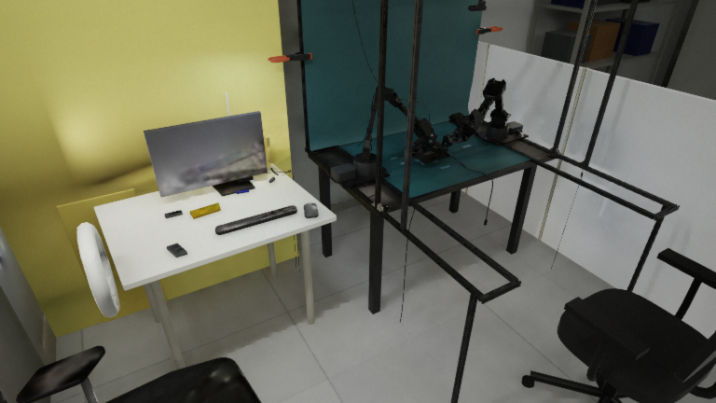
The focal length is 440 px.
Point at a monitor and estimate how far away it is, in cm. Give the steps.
Position in the image: (208, 148)
Edge pixels: (153, 168), (264, 149)
Size in the image = sqrt((264 - 153)^2 + (168 - 149)^2) = 113 px
Real size ≈ 51.7 cm
Distance from the camera = focal length * real size / size in the image = 440 * 51.7 / 113 = 201.3 cm
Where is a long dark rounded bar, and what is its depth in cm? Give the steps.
Position in the image: (292, 208)
Edge pixels: (215, 231), (297, 208)
Size in the image = sqrt((297 - 215)^2 + (231 - 208)^2) = 85 px
Real size ≈ 37.2 cm
Distance from the camera = focal length * real size / size in the image = 440 * 37.2 / 85 = 192.6 cm
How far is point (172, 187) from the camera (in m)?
2.05
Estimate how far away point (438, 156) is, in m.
2.48
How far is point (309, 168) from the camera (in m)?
3.06
